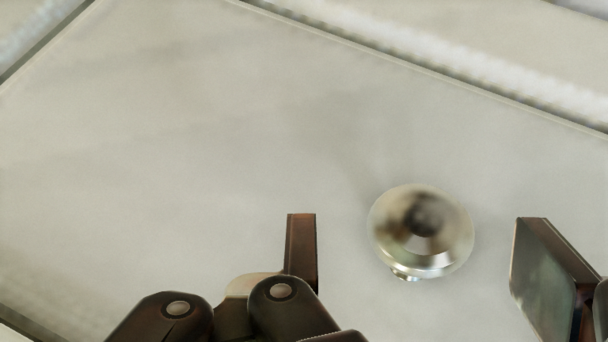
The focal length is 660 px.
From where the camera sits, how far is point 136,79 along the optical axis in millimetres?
249

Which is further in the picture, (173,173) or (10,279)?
(173,173)

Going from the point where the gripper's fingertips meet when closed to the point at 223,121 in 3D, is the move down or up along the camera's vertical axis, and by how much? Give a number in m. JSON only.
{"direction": "up", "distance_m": 0.037}

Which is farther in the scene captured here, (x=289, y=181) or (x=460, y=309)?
(x=289, y=181)

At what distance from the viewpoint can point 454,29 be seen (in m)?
0.27

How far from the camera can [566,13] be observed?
10.98 inches

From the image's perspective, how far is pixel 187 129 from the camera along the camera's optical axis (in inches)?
9.25

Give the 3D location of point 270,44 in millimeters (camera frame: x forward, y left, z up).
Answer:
(263, 13, 51)

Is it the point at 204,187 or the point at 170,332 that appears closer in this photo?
the point at 170,332

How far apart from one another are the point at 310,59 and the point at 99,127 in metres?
0.08

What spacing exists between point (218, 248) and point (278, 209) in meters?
0.02

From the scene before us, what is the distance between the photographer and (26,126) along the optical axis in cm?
23.4

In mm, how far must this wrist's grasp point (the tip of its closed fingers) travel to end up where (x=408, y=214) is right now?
16

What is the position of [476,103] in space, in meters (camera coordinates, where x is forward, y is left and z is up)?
(0.247, -0.065, 0.025)

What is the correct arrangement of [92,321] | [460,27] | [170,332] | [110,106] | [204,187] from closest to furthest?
[170,332] < [92,321] < [204,187] < [110,106] < [460,27]

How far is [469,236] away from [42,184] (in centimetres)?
13.9

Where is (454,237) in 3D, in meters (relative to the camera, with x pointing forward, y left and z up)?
(0.183, -0.042, -0.019)

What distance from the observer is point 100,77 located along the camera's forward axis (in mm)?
249

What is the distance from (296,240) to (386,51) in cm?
14.6

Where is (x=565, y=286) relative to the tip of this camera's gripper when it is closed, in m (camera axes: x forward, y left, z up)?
(-0.036, -0.026, -0.004)

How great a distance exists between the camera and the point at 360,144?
23.3cm

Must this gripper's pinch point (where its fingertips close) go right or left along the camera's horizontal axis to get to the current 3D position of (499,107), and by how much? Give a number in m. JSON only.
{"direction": "right", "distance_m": 0.045}

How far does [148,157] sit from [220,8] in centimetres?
8.2

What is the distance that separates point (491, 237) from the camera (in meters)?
0.21

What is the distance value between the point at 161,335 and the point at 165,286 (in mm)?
92

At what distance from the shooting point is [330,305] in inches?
7.70

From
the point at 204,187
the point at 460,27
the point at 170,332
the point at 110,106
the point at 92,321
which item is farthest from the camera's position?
the point at 460,27
